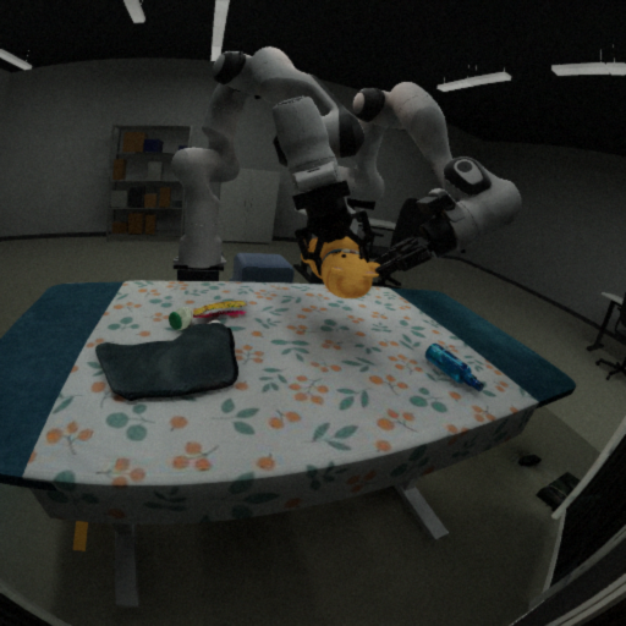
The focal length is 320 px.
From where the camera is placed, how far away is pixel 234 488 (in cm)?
32.5

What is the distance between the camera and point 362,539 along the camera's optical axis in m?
0.913

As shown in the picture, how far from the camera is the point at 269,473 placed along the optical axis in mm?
338

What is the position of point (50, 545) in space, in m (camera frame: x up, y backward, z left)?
(-0.757, -0.590, 0.853)

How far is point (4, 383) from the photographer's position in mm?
339

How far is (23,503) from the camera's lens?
0.673 meters

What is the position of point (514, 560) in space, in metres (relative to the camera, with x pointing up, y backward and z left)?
(-0.936, -0.784, -0.761)

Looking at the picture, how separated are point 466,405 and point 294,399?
0.308 metres

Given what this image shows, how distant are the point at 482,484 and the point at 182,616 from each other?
4.228 ft

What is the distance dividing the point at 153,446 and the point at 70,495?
13.0 centimetres

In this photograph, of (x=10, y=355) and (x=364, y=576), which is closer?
(x=10, y=355)

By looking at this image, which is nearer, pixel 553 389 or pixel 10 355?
pixel 10 355

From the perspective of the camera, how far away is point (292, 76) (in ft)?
1.932

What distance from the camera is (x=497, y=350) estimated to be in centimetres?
75.8

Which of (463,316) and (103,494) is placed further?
(463,316)

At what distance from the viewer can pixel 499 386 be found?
22.98 inches

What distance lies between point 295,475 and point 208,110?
96.8 centimetres
